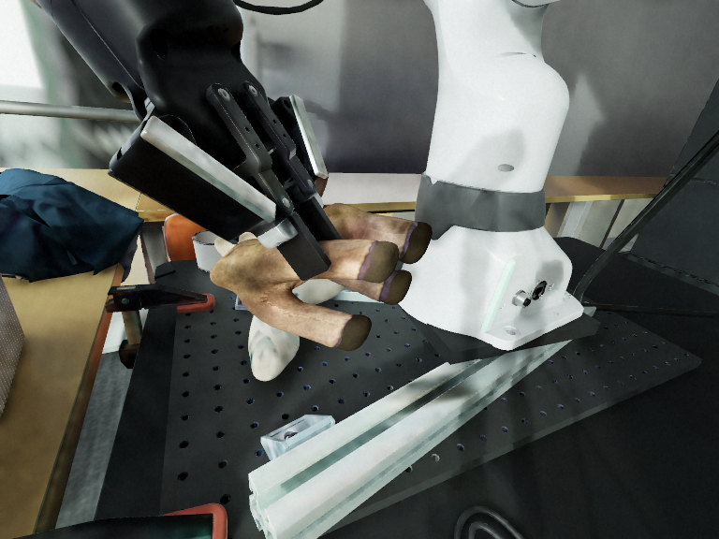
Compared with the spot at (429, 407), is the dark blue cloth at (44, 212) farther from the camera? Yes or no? Yes
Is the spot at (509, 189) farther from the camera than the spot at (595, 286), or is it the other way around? The spot at (595, 286)
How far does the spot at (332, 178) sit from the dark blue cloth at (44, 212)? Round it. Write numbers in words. Thirty-nine inches
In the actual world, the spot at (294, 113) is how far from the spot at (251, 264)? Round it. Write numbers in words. Four inches
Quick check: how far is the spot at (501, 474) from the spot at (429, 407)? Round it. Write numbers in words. Three inches
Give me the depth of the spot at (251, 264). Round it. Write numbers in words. Eight inches
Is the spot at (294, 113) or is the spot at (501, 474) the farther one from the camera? The spot at (501, 474)
